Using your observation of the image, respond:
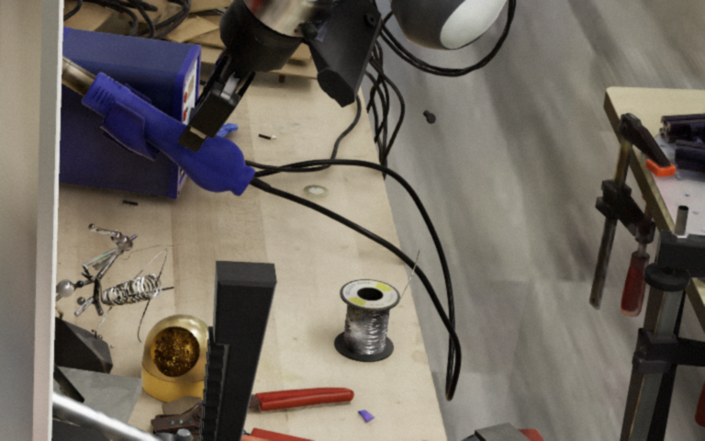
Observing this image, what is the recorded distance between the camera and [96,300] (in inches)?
67.22

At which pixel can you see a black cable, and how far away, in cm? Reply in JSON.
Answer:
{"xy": [311, 170], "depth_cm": 211.2}

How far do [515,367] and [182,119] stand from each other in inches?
67.17

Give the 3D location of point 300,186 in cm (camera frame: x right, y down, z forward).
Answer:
(-5.5, -3.5, 210.6)

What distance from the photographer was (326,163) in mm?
2117

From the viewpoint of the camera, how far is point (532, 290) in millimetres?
3866

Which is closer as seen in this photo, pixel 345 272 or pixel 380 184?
pixel 345 272

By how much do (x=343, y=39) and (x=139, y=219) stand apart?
313 mm

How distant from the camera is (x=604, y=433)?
11.307ft

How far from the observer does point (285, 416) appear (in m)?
1.720

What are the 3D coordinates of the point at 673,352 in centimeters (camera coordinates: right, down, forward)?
(33.3, 13.7, 207.3)

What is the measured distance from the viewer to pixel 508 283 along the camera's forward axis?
3.882 meters

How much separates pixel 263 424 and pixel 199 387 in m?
0.065

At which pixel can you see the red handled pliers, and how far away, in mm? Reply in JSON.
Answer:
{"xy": [272, 398], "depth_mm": 1721}

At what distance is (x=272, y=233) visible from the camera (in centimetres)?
200.9

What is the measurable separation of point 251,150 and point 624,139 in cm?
44.8

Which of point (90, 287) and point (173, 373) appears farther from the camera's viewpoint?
point (90, 287)

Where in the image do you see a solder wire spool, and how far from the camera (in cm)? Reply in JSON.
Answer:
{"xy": [361, 330], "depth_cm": 180.4}

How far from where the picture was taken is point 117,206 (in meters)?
2.030

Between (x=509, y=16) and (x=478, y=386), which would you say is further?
(x=478, y=386)
